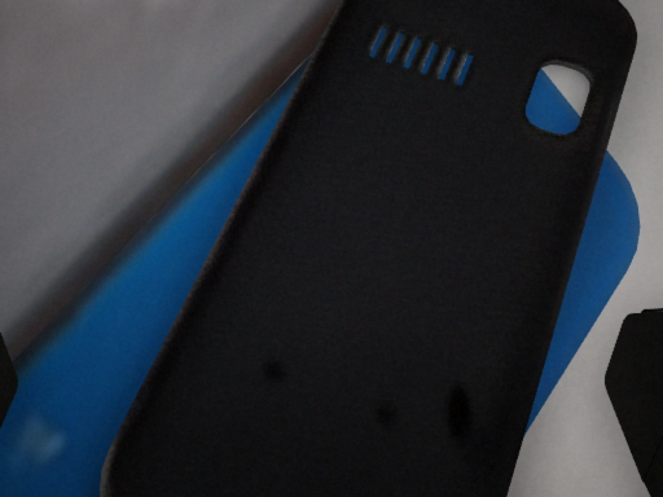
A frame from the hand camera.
Lining my fingers up with point (363, 412) takes a sideways move of 0.3in to the right.
The remaining forward travel before the fingers are even with point (363, 412) is 0.3in.
Horizontally, point (425, 11) is offset from the gripper to the right.
The TCP must translate sideways to align with point (251, 317), by 0.4in to the left.
